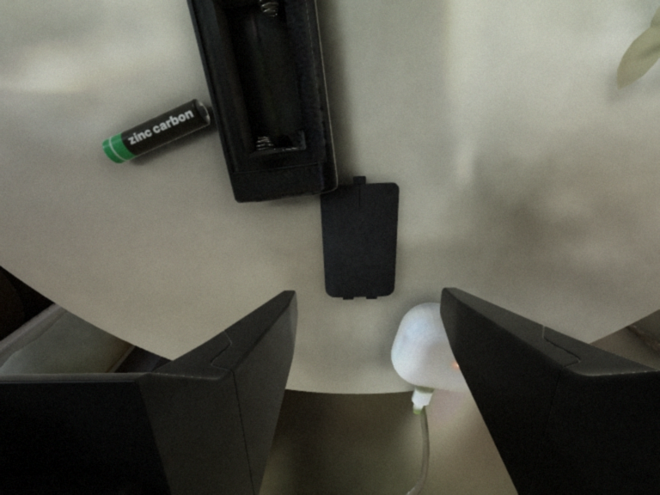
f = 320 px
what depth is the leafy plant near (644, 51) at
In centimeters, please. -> 10.2
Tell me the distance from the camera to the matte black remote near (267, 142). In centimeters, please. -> 12.4
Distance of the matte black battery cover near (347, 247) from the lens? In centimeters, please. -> 15.0
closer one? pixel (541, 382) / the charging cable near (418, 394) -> pixel (541, 382)
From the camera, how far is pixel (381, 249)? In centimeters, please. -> 15.0
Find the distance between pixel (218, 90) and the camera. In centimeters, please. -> 11.0
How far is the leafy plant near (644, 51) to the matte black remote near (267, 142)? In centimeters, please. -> 12.9
